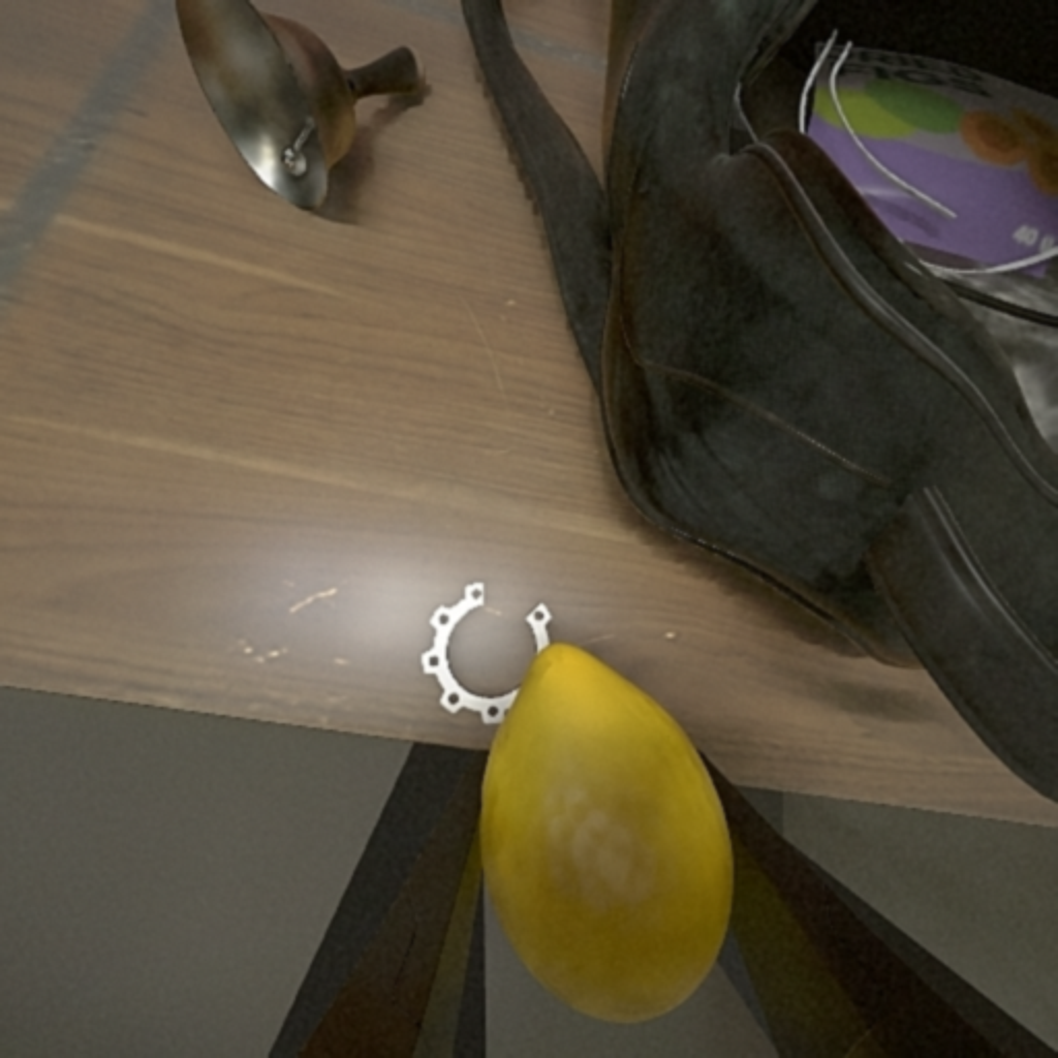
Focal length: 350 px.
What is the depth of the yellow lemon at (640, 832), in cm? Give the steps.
Physical size ≈ 5.4 cm
Edges: (479, 832), (729, 832)
Size in the image = 729 - 479 = 250 px
Distance from the camera = focal length · physical size / size in the image = 350 · 5.4 / 250 = 7.6 cm
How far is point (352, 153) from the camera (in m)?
0.21
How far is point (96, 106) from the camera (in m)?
0.20
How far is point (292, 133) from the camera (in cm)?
19.8
